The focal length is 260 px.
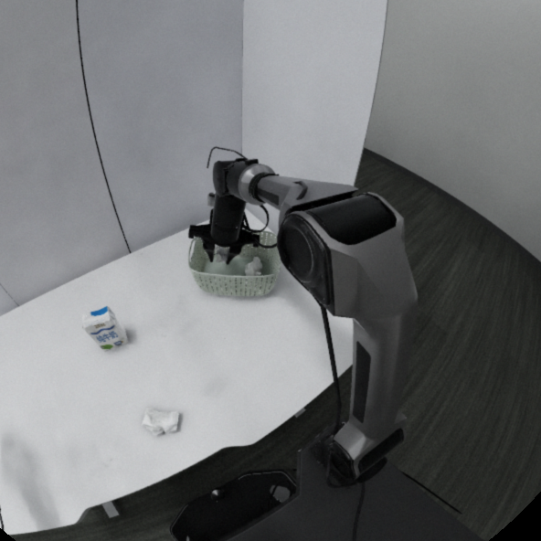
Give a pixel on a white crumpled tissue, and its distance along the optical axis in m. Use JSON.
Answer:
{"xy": [164, 423], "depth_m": 0.404}

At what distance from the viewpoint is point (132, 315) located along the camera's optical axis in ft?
1.850

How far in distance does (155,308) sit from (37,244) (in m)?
0.354

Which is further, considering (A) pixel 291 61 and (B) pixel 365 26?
(A) pixel 291 61

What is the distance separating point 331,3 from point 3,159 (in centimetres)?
70.5

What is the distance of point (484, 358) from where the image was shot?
128.6 centimetres

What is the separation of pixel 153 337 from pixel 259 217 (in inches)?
18.97

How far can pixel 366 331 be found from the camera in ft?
0.653

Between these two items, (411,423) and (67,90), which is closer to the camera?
(67,90)

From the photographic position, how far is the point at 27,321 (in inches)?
19.33

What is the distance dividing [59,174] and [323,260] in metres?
0.584

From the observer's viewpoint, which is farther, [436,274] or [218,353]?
[436,274]

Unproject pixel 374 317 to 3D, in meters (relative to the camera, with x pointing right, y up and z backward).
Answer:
(0.079, -0.037, -0.189)

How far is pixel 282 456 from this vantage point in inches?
38.54

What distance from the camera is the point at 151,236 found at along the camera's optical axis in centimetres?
71.0

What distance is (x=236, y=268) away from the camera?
68.4cm

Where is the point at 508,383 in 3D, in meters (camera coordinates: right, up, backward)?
(1.581, -0.806, -1.148)

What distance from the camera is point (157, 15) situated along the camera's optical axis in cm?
31.8
